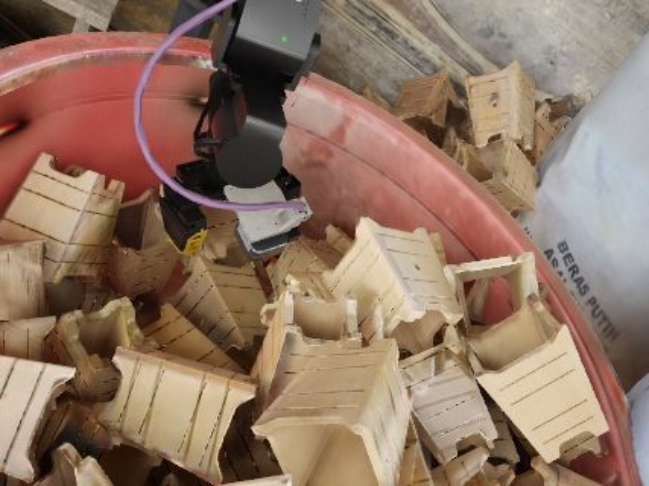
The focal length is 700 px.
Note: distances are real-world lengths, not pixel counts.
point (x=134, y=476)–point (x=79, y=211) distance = 24.8 cm
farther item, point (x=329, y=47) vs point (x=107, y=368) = point (x=329, y=47)
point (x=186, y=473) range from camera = 58.7 cm
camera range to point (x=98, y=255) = 69.3 cm
